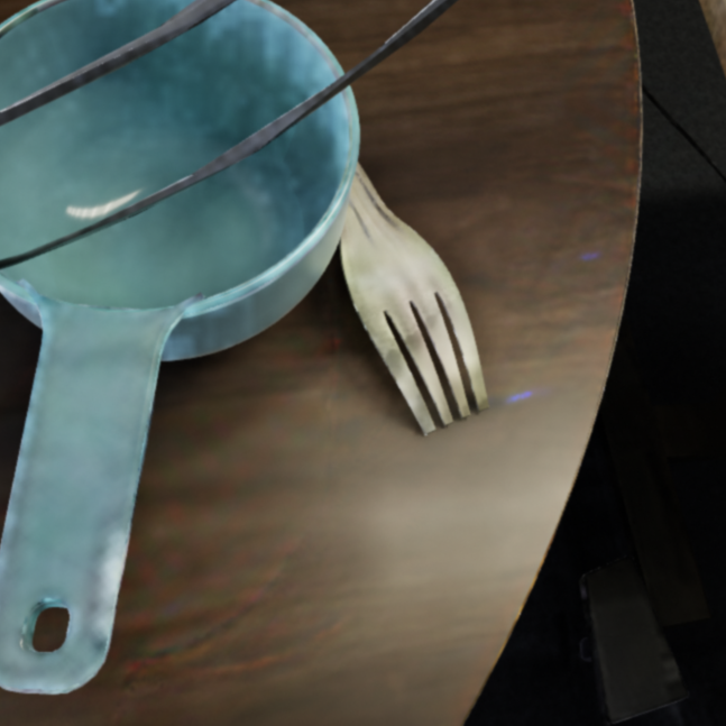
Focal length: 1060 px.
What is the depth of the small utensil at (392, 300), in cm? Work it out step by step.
Real size: about 2.6 cm
Endpoints: (359, 317), (448, 272)
Apparent size = sqrt((448 - 359)^2 + (317 - 272)^2) = 100 px
Depth = focal length * real size / apparent size = 1060 * 2.6 / 100 = 27.6 cm
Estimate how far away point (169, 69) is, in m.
0.276
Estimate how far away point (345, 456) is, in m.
0.261
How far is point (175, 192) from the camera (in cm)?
22.0
